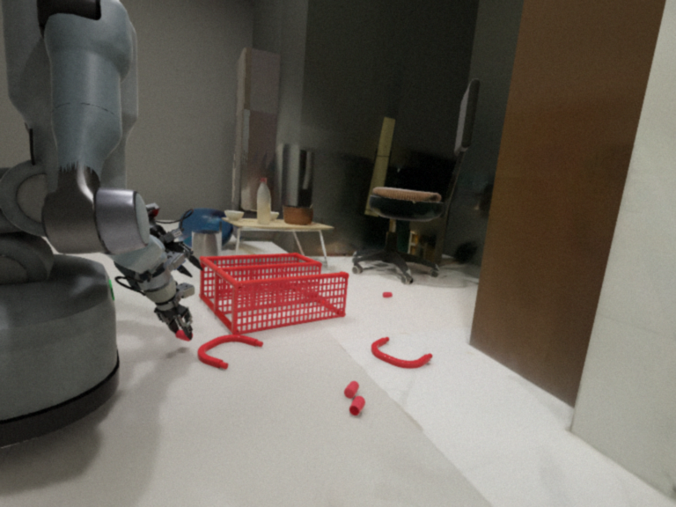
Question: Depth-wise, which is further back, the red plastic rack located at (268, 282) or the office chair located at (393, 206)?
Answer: The office chair

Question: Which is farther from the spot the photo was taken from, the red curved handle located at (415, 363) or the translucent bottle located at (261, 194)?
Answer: The translucent bottle

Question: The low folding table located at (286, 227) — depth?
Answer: About 1.913 m

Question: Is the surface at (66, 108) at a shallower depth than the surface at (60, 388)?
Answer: Yes

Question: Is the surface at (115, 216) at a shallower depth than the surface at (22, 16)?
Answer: Yes

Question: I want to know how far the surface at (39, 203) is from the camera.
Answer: About 0.672 m

